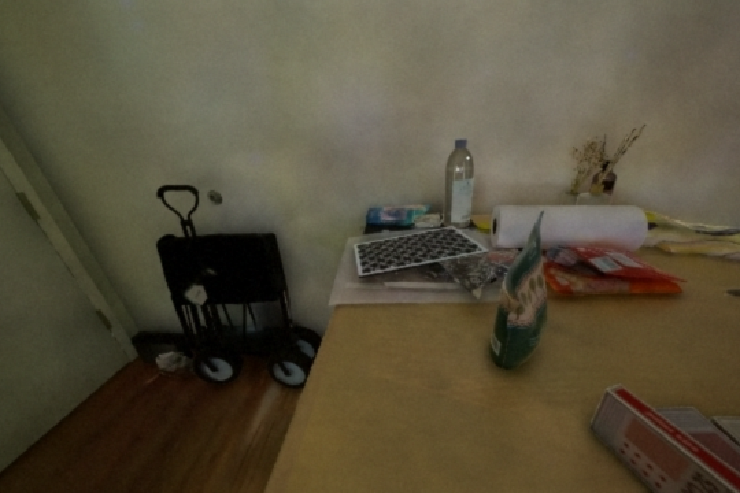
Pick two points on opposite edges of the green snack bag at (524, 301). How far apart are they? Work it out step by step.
Real size: about 19.4 cm
Endpoints: (509, 369), (540, 235)
Size in the image = sqrt((540 - 509)^2 + (369 - 235)^2) = 138 px
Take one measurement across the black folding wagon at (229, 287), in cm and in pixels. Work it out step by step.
Real size: about 51.2 cm
Endpoints: (174, 304), (283, 271)
Size in the image = sqrt((283 - 174)^2 + (304 - 271)^2) = 114 px
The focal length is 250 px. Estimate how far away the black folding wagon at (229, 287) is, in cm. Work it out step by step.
Distance from the camera = focal length * real size / size in the image = 250 * 51.2 / 114 = 112.3 cm
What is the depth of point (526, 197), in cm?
88.4
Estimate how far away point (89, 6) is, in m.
0.840
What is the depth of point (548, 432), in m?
0.283
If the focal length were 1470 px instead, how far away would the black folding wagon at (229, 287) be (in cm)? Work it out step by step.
Distance from the camera = focal length * real size / size in the image = 1470 * 51.2 / 114 = 660.2 cm
